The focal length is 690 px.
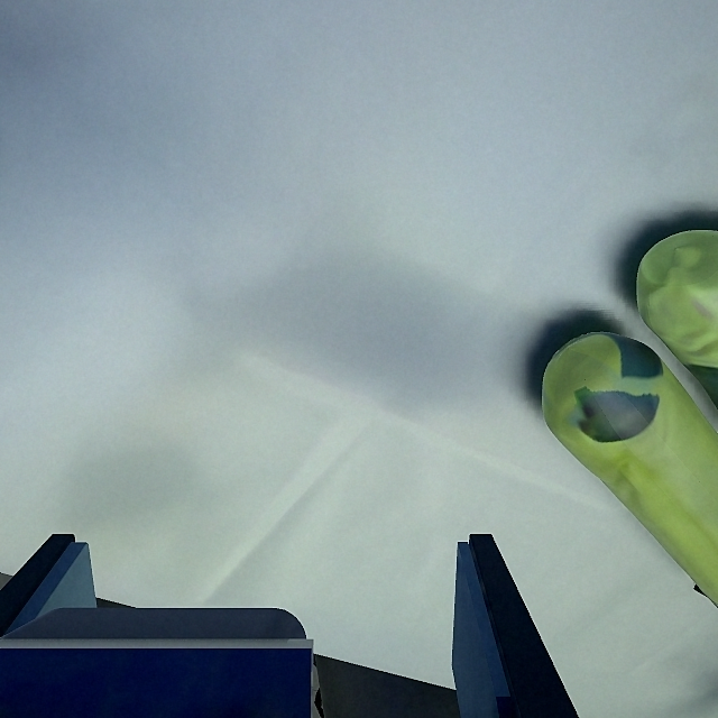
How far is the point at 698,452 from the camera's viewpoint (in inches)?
11.06

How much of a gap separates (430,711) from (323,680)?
116 mm

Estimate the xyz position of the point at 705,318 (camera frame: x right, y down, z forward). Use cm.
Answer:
(12.4, -1.5, 24.8)

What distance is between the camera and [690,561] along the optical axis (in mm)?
325

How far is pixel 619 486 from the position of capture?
11.49 inches

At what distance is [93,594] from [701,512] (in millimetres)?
255

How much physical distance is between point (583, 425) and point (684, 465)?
4.9 cm

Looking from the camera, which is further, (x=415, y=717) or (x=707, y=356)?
(x=415, y=717)

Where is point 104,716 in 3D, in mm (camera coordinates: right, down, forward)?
(-16, 22, 42)

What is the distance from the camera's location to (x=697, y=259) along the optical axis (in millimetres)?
251

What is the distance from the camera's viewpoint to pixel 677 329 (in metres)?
0.257

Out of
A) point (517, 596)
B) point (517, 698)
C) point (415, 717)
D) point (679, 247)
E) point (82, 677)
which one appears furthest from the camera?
point (415, 717)

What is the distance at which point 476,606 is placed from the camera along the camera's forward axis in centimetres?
11.1

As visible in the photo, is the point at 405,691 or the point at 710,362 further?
the point at 405,691

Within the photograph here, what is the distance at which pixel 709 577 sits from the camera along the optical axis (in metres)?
0.332

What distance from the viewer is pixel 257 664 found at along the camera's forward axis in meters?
0.043

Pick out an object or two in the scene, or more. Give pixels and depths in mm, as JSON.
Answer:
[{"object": "light green cylinder", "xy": [663, 457], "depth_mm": 273}]
